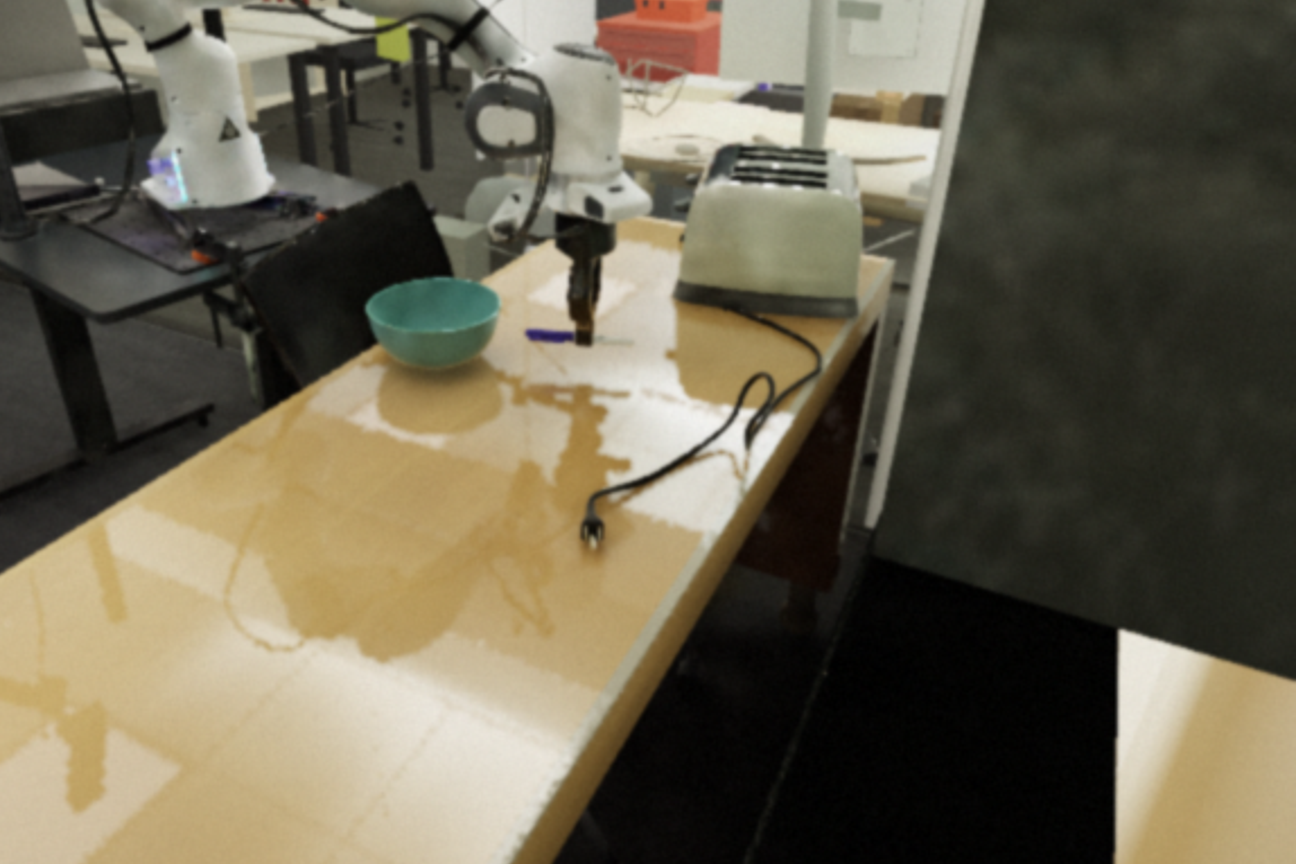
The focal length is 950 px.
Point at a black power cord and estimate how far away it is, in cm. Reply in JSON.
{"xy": [590, 522], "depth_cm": 88.5}
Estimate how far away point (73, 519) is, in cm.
223.6
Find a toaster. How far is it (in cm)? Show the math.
Location: (748, 201)
Edge pixels: (686, 225), (862, 234)
Size in pixels = √((862 − 686)² + (234 − 225)²) = 176 px
Physical size ≈ 24.2 cm
Distance from the camera = focal length × physical size ÷ size in pixels = 950 × 24.2 ÷ 176 = 130.6 cm
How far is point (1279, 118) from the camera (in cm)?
148.4
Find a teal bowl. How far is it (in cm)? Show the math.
Location: (403, 323)
Edge pixels: (370, 322), (496, 322)
Size in pixels = 496 − 370 = 126 px
Physical size ≈ 15.4 cm
Distance from the camera = focal length × physical size ÷ size in pixels = 950 × 15.4 ÷ 126 = 116.1 cm
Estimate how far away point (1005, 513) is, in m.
1.966
